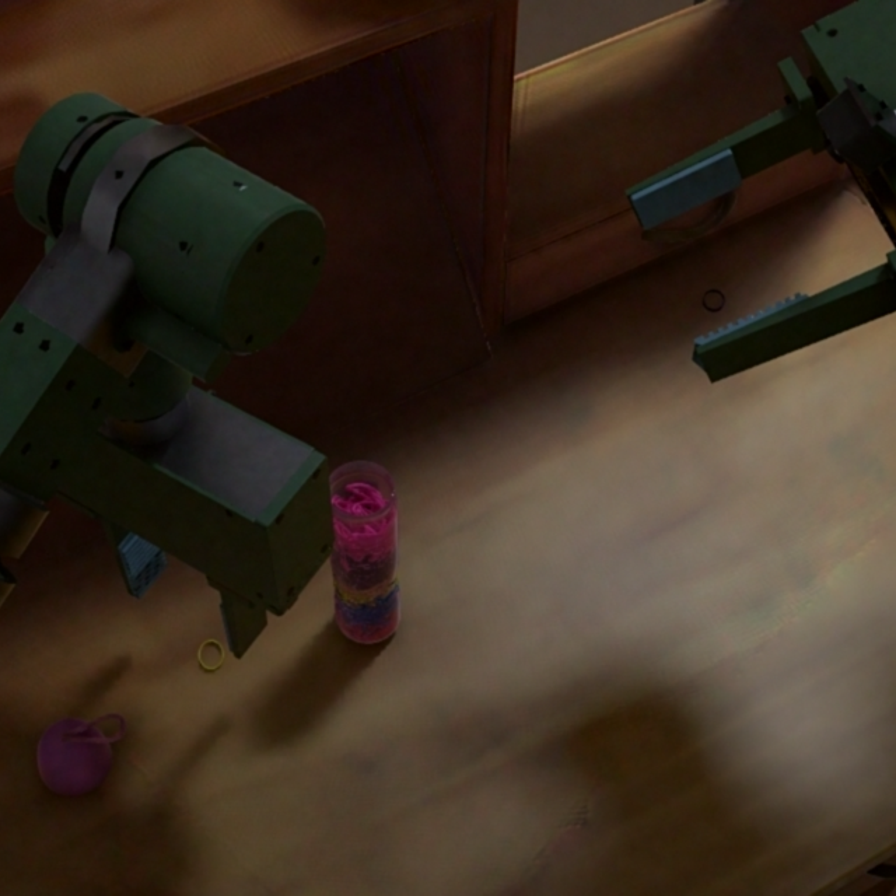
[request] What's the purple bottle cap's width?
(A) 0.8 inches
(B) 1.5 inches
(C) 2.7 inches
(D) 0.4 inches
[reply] B
